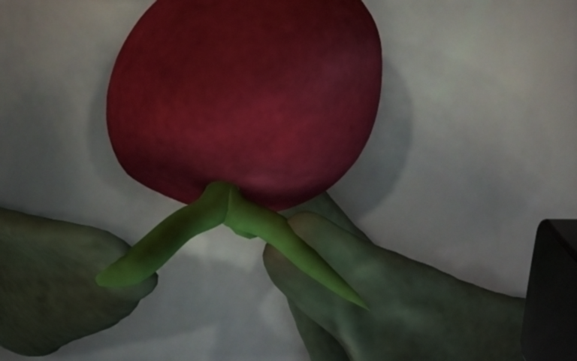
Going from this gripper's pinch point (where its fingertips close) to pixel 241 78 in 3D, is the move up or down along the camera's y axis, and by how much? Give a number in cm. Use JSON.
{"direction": "up", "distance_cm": 2.9}

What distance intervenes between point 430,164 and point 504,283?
0.044 metres

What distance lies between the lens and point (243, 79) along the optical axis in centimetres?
13.7

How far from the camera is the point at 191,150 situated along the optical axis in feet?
0.480

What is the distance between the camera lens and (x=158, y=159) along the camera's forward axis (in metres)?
0.153

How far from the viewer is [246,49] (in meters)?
0.137

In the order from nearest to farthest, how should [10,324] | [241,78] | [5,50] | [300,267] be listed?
[241,78] < [300,267] < [10,324] < [5,50]

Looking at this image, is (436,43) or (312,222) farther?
(436,43)

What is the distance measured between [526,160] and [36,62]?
0.503ft

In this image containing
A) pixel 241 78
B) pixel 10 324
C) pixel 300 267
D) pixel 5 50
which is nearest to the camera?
pixel 241 78

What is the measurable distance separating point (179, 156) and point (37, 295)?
0.051 metres

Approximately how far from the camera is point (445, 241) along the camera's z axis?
209mm

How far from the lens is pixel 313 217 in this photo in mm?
157

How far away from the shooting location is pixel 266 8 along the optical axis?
139 mm

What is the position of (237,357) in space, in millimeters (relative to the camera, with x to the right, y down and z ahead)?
(-16, 56, 211)

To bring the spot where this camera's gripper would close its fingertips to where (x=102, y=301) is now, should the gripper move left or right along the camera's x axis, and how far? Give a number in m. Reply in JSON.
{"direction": "left", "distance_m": 0.032}

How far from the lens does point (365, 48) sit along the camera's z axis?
14.9 centimetres

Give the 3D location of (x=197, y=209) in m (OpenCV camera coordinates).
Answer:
(-0.020, 0.006, 0.149)

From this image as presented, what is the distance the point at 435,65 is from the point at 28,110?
0.412 feet

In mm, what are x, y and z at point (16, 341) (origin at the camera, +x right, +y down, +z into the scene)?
(-76, 45, 189)

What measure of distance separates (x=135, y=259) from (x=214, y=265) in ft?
0.235

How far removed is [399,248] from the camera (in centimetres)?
20.9

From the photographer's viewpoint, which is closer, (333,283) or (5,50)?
(333,283)

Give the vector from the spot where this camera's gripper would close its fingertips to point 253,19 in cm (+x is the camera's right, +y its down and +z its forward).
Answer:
(0.2, -4.2, 3.4)

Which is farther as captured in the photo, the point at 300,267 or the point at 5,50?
the point at 5,50

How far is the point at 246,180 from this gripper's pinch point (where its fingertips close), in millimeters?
49

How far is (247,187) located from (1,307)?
0.079 metres
